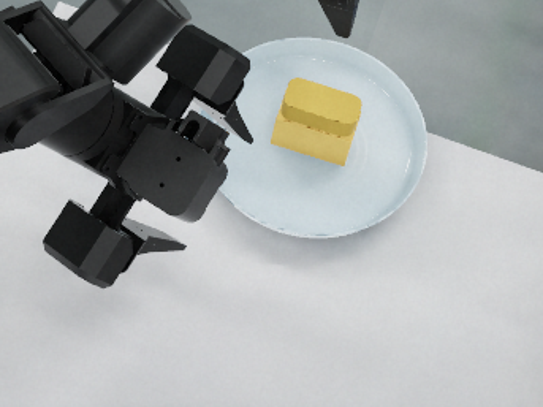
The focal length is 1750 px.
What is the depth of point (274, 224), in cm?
134.9
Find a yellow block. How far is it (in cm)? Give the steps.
Location: (322, 133)
Edges: (280, 109), (354, 132)
Apparent size = √((354 - 280)² + (132 - 109)²) = 77 px
Real size ≈ 6.0 cm
Depth = focal length · real size / apparent size = 1750 · 6.0 / 77 = 136.4 cm
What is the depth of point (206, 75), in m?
1.202
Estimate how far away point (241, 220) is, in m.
1.350
